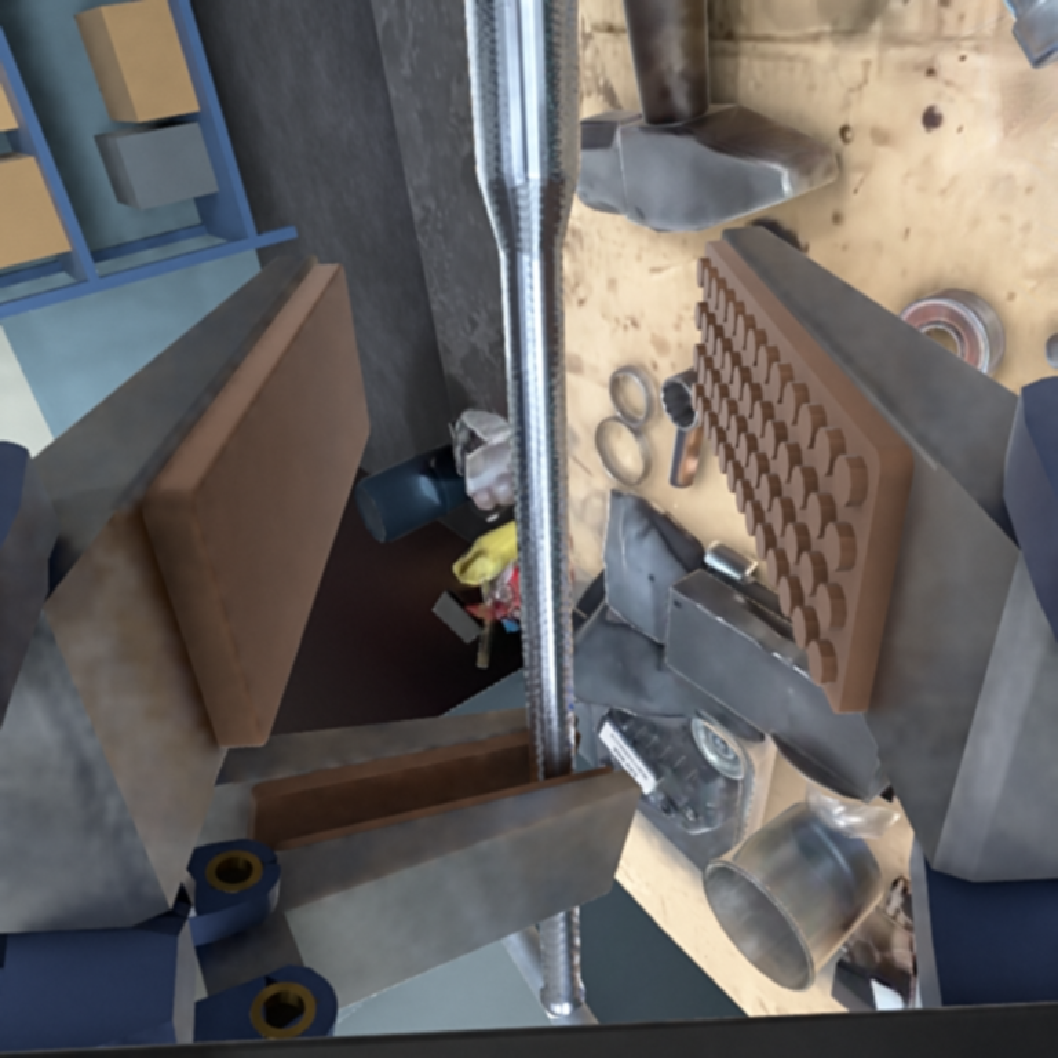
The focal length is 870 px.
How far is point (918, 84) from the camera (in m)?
0.307
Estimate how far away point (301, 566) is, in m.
0.072
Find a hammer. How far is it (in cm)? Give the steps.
Pixel: (657, 172)
Edge pixels: (707, 30), (707, 228)
Apparent size = 228 - 30 = 198 px
Real size ≈ 7.7 cm
Depth = focal length * real size / apparent size = 870 * 7.7 / 198 = 33.8 cm
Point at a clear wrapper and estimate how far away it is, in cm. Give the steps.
Pixel: (872, 817)
Edge pixels: (804, 800), (887, 829)
Apparent size = sqrt((887 - 804)^2 + (829 - 800)^2) = 88 px
Real size ≈ 4.6 cm
Depth = focal length * real size / apparent size = 870 * 4.6 / 88 = 45.5 cm
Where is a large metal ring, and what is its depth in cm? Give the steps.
Pixel: (646, 474)
Edge pixels: (607, 417), (640, 483)
Apparent size = sqrt((640 - 607)^2 + (483 - 417)^2) = 74 px
Real size ≈ 4.5 cm
Depth = focal length * real size / apparent size = 870 * 4.5 / 74 = 52.9 cm
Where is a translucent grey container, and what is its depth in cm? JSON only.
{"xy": [838, 882], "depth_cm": 48.5}
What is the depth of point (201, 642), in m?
0.055
